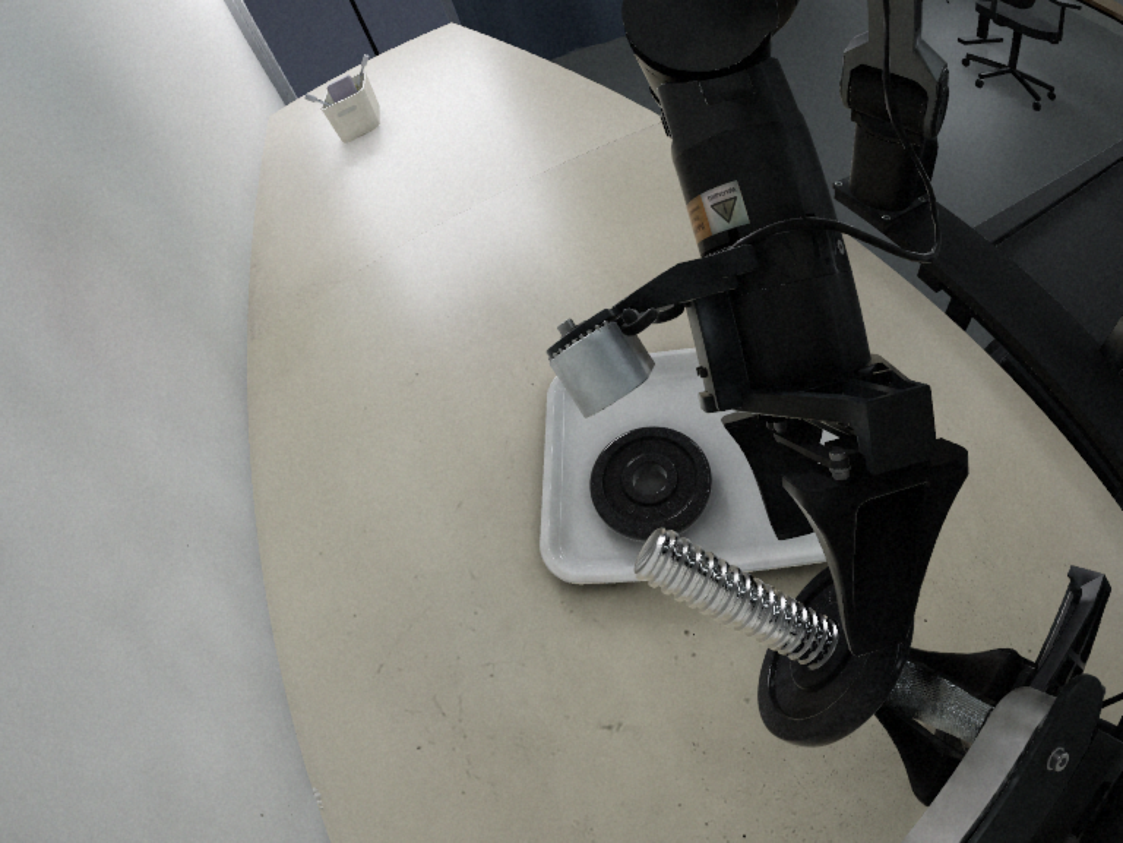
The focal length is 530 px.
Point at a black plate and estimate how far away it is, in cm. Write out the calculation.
Location: (626, 467)
Edges: (590, 495), (710, 470)
Size in pixels = √((710 - 590)² + (495 - 470)²) = 123 px
Actual size ≈ 9.1 cm
Depth = focal length × actual size / size in pixels = 530 × 9.1 / 123 = 39.2 cm
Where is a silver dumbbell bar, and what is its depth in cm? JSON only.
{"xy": [752, 603], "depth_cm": 19.7}
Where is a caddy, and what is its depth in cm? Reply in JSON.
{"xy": [358, 120], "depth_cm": 95.0}
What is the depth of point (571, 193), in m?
0.642
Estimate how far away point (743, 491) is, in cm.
37.7
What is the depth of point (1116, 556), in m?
0.251
